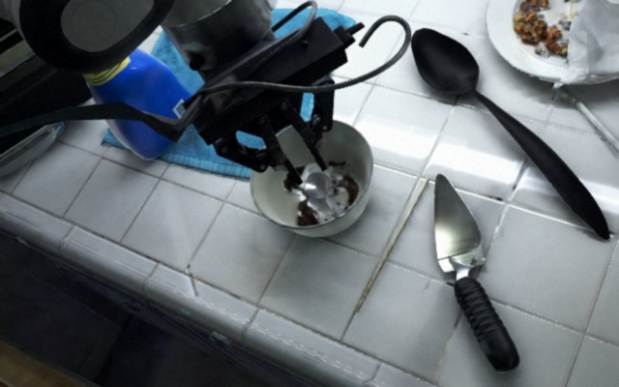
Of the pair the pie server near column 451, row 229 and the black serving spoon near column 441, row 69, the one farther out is the black serving spoon.
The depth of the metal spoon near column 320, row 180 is eighty-one centimetres.
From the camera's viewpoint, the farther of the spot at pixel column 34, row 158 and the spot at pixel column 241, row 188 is the spot at pixel column 34, row 158.
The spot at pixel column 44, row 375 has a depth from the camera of ninety-seven centimetres.
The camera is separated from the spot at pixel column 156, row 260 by eighty-four centimetres.
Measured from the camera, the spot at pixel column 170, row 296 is eighty centimetres away.
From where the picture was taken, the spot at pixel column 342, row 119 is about eighty-six centimetres away.
